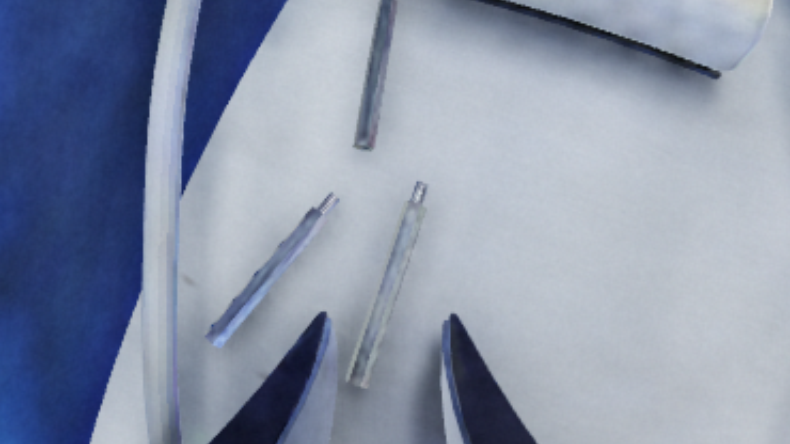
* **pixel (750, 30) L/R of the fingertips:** Right.
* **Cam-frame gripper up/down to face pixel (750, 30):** Up.
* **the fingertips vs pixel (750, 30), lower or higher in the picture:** Lower.
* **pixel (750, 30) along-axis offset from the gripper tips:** 3.4 cm.
